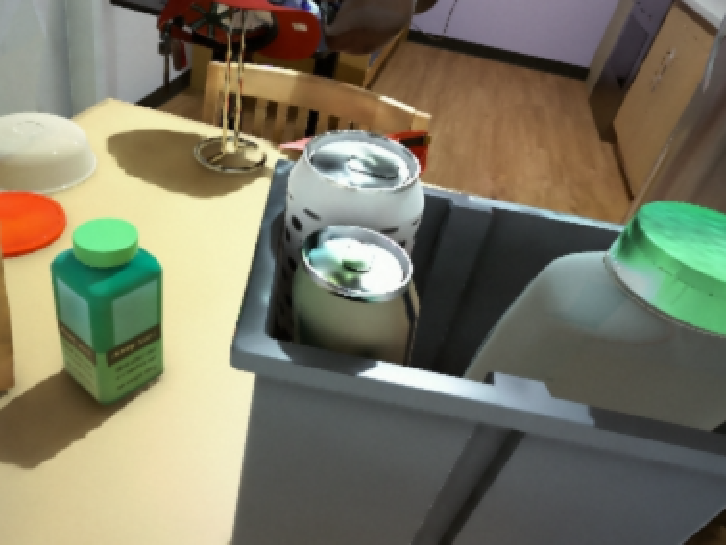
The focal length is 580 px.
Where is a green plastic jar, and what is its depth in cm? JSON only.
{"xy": [120, 319], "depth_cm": 54.4}
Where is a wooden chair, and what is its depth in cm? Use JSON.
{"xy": [379, 110], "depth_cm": 115.4}
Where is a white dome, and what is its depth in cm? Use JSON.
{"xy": [47, 164], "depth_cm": 89.8}
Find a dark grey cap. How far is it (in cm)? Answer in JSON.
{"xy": [369, 35], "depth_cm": 99.7}
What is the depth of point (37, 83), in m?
2.331
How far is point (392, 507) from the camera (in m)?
0.275
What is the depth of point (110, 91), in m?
2.626
